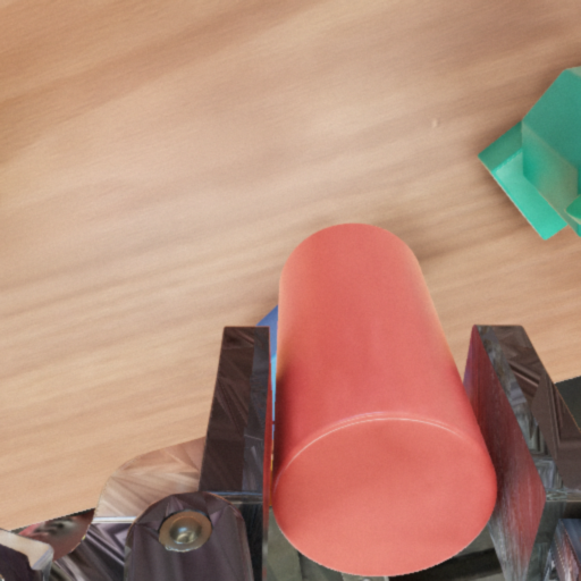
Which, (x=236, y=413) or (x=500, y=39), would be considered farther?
(x=500, y=39)

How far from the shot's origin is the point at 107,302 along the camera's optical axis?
217 millimetres

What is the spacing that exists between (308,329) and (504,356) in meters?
0.030

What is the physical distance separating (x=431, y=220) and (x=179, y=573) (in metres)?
0.160

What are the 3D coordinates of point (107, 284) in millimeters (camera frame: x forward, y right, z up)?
(214, -58, 2)

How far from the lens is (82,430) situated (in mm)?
242

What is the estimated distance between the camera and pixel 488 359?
98mm

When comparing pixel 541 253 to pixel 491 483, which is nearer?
pixel 491 483

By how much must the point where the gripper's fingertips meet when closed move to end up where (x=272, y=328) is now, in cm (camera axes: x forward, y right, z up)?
(9.5, -1.8, 0.2)

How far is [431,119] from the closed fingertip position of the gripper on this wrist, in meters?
0.103

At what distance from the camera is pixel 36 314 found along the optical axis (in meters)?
0.219

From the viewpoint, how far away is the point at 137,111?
0.617 feet

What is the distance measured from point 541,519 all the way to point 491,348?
1.14 inches

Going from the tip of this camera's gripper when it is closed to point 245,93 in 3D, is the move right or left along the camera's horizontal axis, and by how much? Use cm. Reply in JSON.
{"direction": "left", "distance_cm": 2.5}

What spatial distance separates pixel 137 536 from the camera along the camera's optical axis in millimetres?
66

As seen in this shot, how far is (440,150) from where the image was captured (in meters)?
0.195

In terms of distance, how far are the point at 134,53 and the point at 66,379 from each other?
4.41 inches

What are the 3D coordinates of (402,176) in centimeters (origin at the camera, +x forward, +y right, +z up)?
(19.8, 3.3, 3.3)

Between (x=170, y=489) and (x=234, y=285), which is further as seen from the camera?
(x=234, y=285)

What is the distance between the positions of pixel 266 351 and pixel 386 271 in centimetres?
3.0

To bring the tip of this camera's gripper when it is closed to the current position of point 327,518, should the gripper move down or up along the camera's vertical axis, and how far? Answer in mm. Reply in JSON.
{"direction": "down", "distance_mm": 17}

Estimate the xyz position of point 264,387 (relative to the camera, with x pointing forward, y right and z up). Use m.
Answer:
(0.091, -0.003, -0.013)

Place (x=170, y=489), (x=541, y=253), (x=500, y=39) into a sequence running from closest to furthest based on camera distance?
(x=170, y=489), (x=500, y=39), (x=541, y=253)

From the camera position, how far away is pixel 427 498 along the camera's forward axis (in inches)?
3.51

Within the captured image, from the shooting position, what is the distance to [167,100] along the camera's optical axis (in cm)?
18.7

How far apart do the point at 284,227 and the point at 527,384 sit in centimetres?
12.3

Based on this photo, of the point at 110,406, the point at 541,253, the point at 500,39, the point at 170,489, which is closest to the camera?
the point at 170,489
